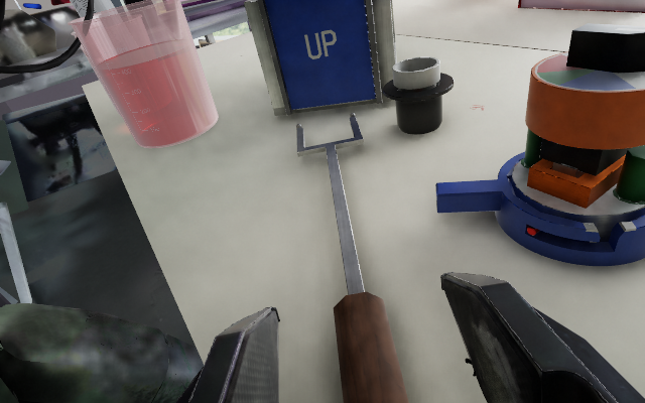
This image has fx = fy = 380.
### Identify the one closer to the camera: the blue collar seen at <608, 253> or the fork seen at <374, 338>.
The fork.

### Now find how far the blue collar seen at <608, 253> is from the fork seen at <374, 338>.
Approx. 10 cm.

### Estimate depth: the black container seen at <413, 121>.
Approx. 28 cm.

